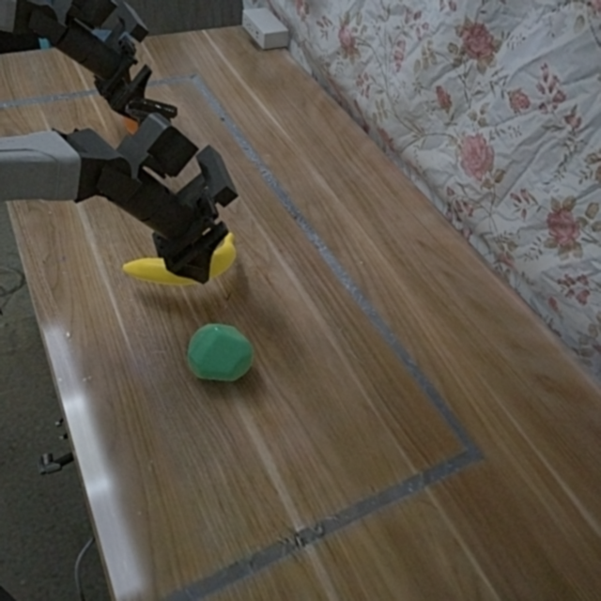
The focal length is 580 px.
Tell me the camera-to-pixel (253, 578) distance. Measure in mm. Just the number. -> 644
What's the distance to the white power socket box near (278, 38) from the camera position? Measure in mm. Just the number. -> 1442
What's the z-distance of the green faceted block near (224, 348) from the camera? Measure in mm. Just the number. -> 751
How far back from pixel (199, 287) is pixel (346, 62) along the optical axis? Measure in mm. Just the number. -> 243
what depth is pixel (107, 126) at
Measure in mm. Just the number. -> 1179
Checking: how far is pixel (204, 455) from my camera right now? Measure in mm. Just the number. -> 734
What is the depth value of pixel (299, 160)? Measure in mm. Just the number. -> 1164
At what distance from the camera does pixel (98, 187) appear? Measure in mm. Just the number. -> 635
